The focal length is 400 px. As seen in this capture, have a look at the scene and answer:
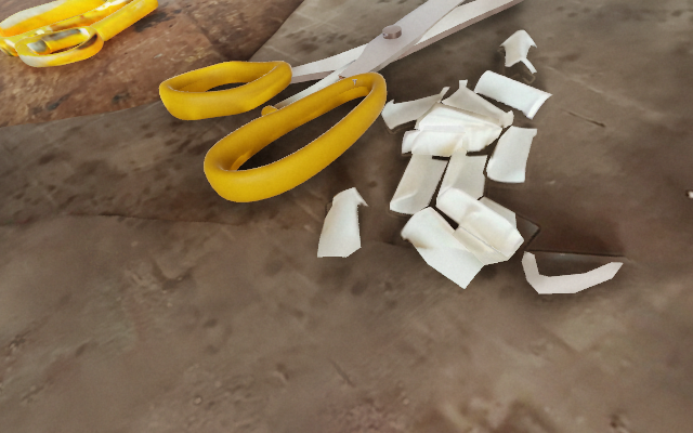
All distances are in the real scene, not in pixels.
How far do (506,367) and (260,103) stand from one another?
0.146m

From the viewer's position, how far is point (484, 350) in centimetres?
10.6

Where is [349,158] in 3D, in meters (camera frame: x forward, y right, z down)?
(0.158, 0.001, -0.023)

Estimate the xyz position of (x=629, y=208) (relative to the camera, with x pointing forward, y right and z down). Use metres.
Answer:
(0.126, 0.089, -0.003)

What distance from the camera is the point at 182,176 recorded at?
16.3 cm

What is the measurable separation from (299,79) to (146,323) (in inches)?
4.91

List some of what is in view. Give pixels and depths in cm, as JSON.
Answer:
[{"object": "yellow handled scissors", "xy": [435, 22], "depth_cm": 20.0}]

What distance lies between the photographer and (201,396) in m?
0.106

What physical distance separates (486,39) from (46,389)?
21.9 cm

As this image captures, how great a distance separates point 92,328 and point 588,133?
179 mm

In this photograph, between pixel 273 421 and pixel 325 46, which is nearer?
pixel 273 421

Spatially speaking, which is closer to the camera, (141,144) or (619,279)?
(619,279)

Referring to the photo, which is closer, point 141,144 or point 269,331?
point 269,331

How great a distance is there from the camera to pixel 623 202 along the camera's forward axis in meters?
0.128

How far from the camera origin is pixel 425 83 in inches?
7.13

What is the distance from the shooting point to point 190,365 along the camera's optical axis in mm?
111

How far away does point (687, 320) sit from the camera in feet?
0.339

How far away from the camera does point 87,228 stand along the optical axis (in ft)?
0.474
